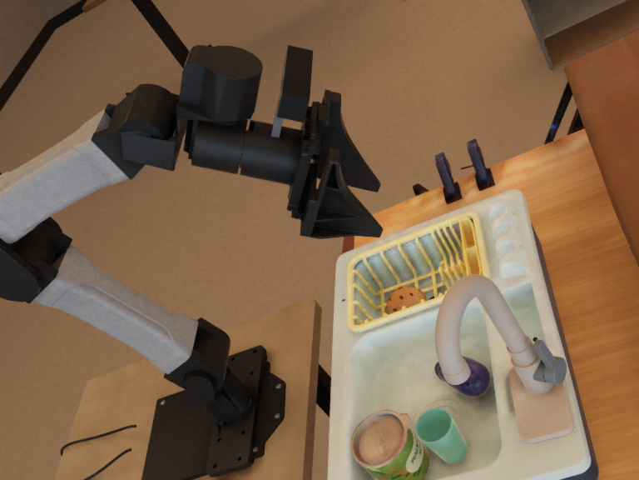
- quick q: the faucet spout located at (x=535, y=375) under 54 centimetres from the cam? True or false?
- False
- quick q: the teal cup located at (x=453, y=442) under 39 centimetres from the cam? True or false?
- False
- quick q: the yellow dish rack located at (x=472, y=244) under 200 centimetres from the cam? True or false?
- True
